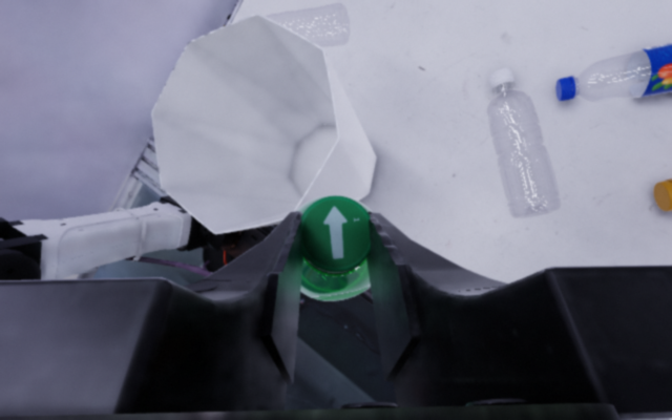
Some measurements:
Query: the depth at the white bin at (221, 124)? (in cm)
Result: Relative to the camera, the white bin at (221, 124) sits at a depth of 47.9 centimetres.
Query: Checking: how far is the clear plastic bottle at (524, 189) from my camera right now? (in cm)
Result: Measured from the camera, the clear plastic bottle at (524, 189) is 47.1 centimetres away.
Query: From where this photo was taken, how far away is the spot at (332, 253)? (in cm)
Result: The spot at (332, 253) sits 13.2 centimetres from the camera.
Query: Can you estimate how far the spot at (297, 159) is from the spot at (165, 146)? (in cm)
Result: Between the spot at (165, 146) and the spot at (297, 159), the distance is 27.8 centimetres.
Query: Measure how far the clear plastic bottle at (524, 189) and the white bin at (221, 124) are from each other. (in cm)
Result: Going straight from the clear plastic bottle at (524, 189) to the white bin at (221, 124) covers 41.7 centimetres.
Query: distance from the spot at (332, 253) to the spot at (626, 46)? (in cm)
Result: distance from the spot at (332, 253) to the spot at (626, 46) is roughly 59.8 centimetres
Query: What is the true 3D distance from the spot at (410, 5) to the spot at (87, 163)? (in cm)
Result: Taking depth into account, the spot at (410, 5) and the spot at (87, 163) are 66.4 centimetres apart.
